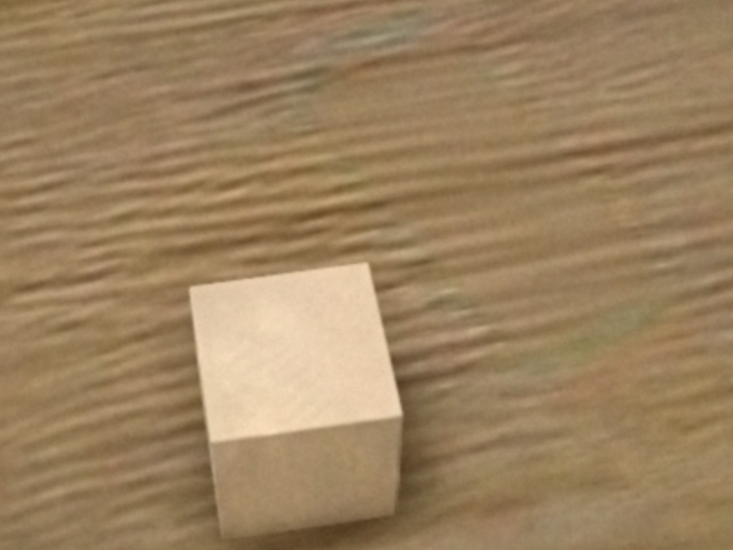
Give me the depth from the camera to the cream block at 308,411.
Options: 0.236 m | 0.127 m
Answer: 0.236 m
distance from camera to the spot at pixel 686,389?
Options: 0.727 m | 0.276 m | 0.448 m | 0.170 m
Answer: 0.276 m
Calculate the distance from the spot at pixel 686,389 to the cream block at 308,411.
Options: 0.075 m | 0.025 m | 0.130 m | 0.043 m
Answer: 0.075 m
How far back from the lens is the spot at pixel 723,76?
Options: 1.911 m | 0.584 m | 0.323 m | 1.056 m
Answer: 0.323 m
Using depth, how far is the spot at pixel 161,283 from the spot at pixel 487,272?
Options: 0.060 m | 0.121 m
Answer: 0.060 m
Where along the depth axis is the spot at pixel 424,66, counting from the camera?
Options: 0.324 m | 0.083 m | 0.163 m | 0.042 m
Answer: 0.324 m
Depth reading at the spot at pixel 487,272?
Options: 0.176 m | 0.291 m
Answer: 0.291 m
